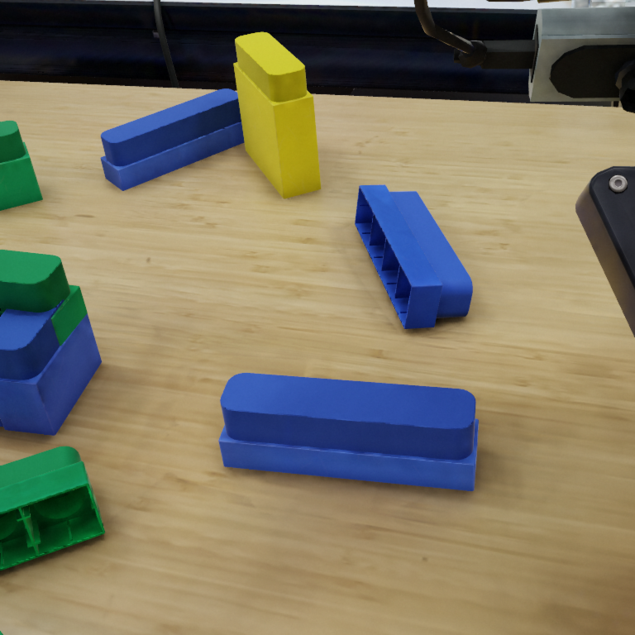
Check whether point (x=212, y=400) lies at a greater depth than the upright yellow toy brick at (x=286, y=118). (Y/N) N.
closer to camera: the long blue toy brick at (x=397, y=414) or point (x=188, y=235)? The long blue toy brick at (x=397, y=414).
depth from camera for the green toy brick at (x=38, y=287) 45.1 centimetres.
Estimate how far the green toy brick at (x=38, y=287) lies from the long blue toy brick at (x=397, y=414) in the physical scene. 19.9 centimetres.
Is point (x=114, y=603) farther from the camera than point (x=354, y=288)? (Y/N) N.
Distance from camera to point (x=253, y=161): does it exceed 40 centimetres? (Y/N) Y.
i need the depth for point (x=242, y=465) 43.7 centimetres.
